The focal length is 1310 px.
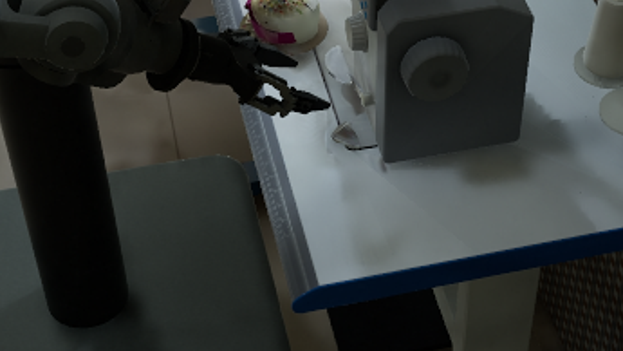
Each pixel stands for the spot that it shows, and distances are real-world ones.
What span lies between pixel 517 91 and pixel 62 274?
0.801 m

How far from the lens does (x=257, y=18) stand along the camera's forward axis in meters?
1.802

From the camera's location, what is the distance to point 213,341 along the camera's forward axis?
2.099m

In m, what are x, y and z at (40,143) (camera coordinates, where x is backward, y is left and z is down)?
(-1.827, 0.369, -0.044)

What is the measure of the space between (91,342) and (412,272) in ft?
2.437

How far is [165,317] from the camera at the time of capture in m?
2.134

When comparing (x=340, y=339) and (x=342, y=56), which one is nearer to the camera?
(x=342, y=56)

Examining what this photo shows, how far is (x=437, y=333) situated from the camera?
92.47 inches

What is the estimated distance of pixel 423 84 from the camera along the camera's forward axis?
4.971ft

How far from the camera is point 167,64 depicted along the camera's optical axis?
132.5 centimetres

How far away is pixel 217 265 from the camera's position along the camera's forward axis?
2.207 meters

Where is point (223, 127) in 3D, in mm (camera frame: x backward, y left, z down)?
(-2822, 188, -103)

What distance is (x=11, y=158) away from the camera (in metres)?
1.884

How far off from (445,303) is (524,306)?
40.9 cm

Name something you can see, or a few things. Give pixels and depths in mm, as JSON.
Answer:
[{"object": "handwheel", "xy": [434, 56], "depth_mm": 1491}, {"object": "white thread cone", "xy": [618, 55], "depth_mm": 1512}]

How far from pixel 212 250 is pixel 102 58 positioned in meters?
0.985
